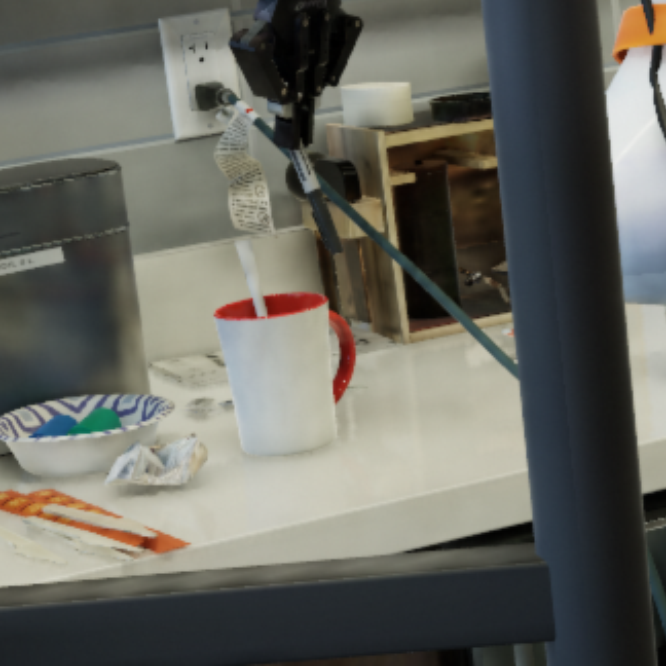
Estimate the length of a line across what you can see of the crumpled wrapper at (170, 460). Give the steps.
Actual span ≈ 7.7 cm
Edges: (109, 472), (207, 454)
Span in pixels = sqrt((207 - 109)^2 + (472 - 454)^2) = 100 px
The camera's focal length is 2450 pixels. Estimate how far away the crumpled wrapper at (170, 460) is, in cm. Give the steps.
Depth = focal length * actual span / span in pixels = 2450 * 7.7 / 100 = 188.7 cm
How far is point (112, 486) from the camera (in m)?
1.86
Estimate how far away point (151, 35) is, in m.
2.27
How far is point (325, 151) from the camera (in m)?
2.35
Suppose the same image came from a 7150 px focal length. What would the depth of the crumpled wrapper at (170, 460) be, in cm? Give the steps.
Depth = focal length * actual span / span in pixels = 7150 * 7.7 / 100 = 550.5 cm
